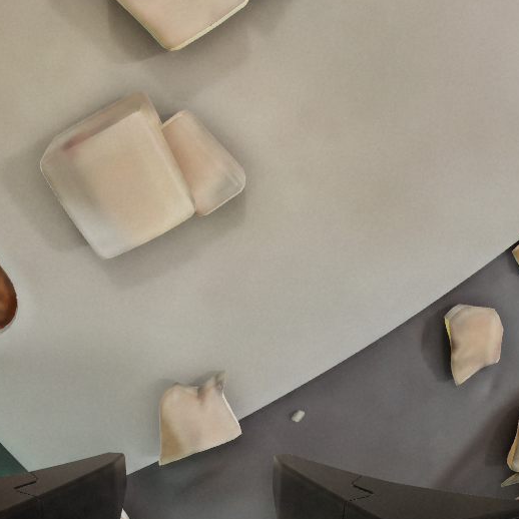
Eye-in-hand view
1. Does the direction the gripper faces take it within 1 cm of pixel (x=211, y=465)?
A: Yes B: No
B
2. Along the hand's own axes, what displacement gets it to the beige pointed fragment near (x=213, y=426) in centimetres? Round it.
right: 0 cm / up: 0 cm / forward: 2 cm
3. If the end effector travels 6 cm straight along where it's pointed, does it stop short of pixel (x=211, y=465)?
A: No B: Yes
A
